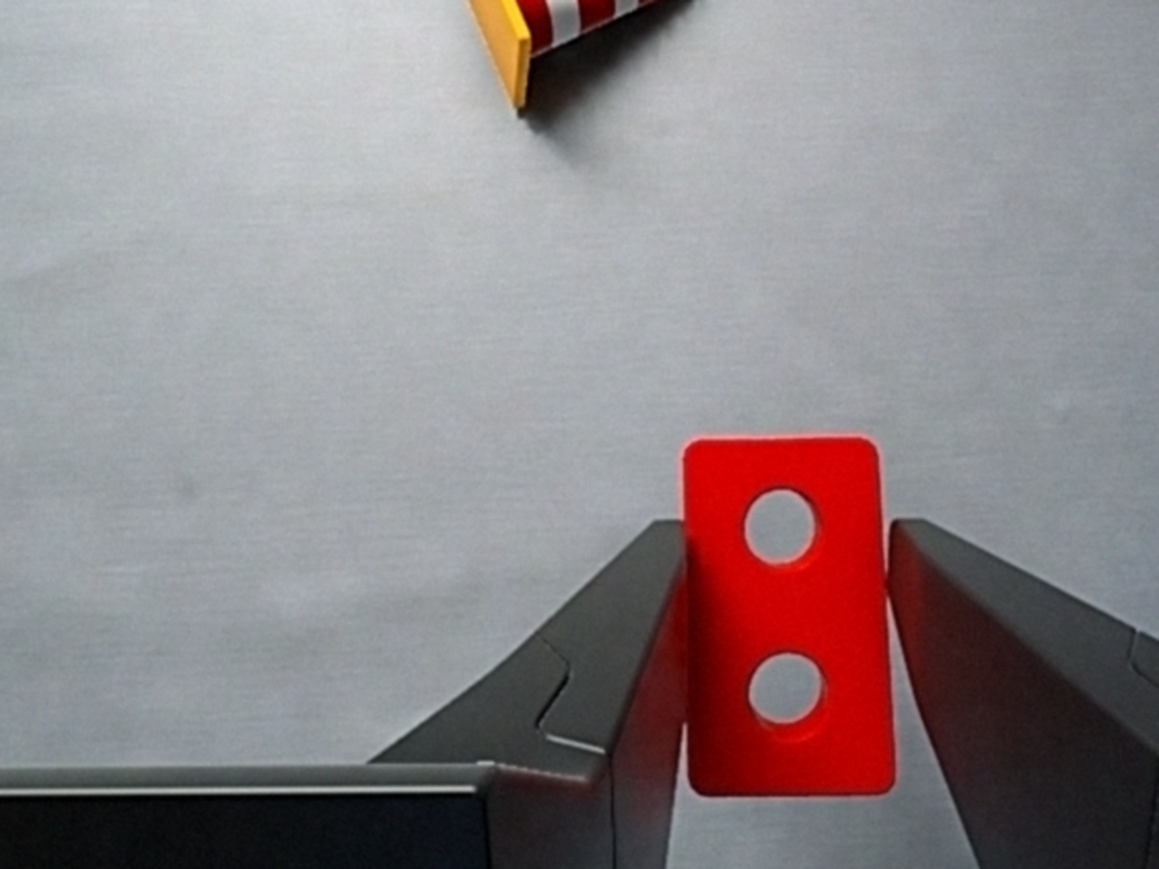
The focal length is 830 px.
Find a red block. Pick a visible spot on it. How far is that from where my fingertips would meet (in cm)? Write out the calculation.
Where the fingertips would meet: pixel (771, 560), depth: about 10.6 cm
Red block: pixel (733, 639), depth: about 10.3 cm
Ahead = object depth - fingertip depth = 10.3 - 10.6 = -0.3 cm
Right of the fingertips: about -0.5 cm
Down from the fingertips: about 0.9 cm
Distance = sqrt(ahead^2 + right^2 + down^2) = sqrt((-0.3)^2 + (-0.5)^2 + 0.9^2) = 1.1 cm
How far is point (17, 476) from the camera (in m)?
0.169
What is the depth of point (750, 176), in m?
0.177
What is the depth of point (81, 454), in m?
0.169
